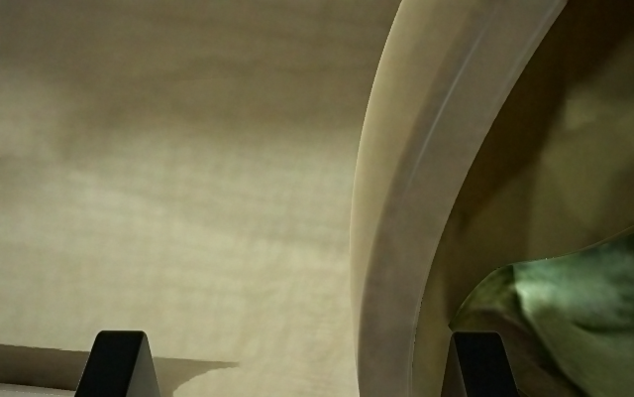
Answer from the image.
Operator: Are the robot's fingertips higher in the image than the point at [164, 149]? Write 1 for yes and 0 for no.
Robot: 0
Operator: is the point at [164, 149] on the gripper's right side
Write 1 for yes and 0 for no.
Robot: 0
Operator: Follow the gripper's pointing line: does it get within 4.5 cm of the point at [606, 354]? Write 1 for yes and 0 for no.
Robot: 0
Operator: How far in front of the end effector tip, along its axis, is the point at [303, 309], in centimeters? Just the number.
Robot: 12.9
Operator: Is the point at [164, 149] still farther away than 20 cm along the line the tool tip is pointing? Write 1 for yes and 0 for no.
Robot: 0
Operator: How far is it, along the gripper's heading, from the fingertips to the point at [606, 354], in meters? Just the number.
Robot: 0.045
